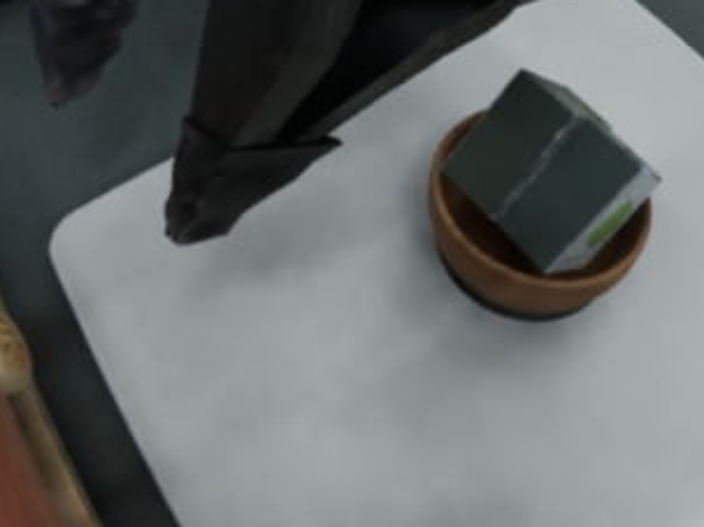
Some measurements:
Quick one: the point at (110,312) or the point at (547,29), which is farther out from the camera? -> the point at (547,29)
which one closer to camera, the point at (259,272) or the point at (586,179)? -> the point at (586,179)
Work out how far the point at (547,29) is from the point at (259,272). -> 16.5 cm
Report the point-to-point distance between the point at (110,312) and the point at (96,470). -> 5.0 cm
Based on this photo, what's the distance between the point at (207,439) and the point at (586,179)? -> 12.6 cm
How far back from the lens is the point at (61,323)? -> 21.1 cm
If I'm looking through this camera, how far away is the point at (96,470)? -> 18.6 cm
